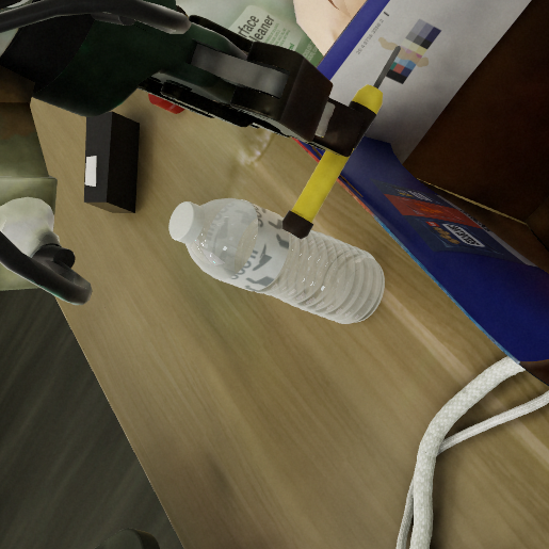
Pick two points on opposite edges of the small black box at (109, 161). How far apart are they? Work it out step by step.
Real span ≈ 6.3 cm
Endpoints: (85, 160), (137, 163)
Apparent span = √((137 - 85)² + (163 - 160)²) = 52 px
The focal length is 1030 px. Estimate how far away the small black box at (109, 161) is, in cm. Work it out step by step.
Distance from the camera = focal length · real span / apparent span = 1030 · 6.3 / 52 = 124.8 cm
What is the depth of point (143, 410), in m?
1.01
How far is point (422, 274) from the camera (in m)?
0.79
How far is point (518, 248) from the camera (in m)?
0.68
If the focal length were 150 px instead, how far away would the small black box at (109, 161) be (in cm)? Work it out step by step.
Distance from the camera = focal length · real span / apparent span = 150 · 6.3 / 52 = 18.2 cm
